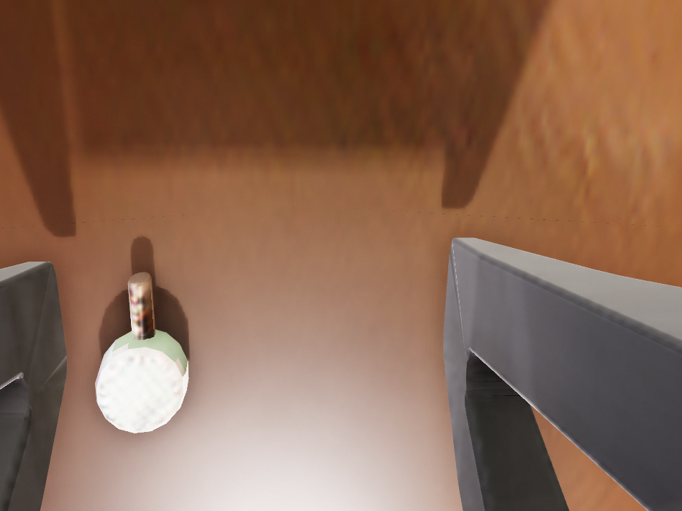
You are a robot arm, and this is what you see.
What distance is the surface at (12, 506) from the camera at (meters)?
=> Approximately 0.091 m
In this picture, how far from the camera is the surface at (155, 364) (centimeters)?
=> Approximately 11.7 cm
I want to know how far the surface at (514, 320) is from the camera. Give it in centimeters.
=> Approximately 7.7 cm
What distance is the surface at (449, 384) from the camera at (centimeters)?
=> Approximately 10.6 cm
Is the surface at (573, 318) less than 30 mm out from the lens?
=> No
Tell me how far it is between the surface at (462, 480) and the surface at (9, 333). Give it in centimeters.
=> Approximately 4.6 cm
